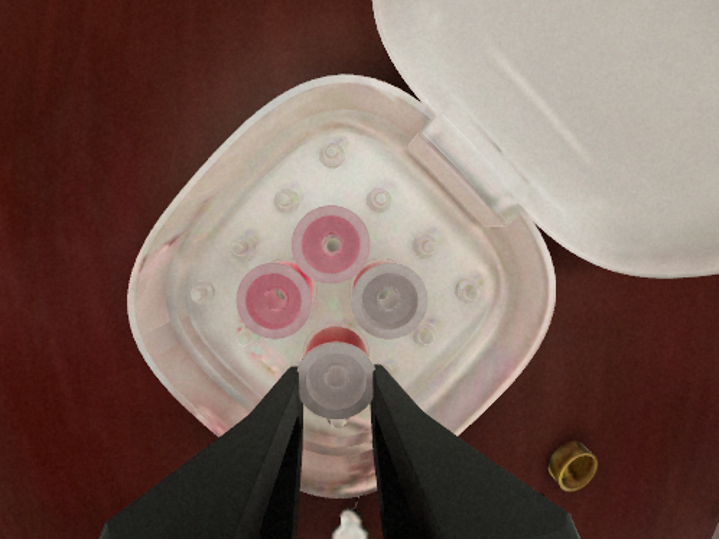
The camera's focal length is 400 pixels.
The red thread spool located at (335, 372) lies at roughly 12.5 cm from the camera.
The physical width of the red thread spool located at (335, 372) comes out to 2.1 cm.
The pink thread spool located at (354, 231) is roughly 2.2 cm across.
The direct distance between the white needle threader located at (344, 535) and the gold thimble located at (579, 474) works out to 11.5 cm.
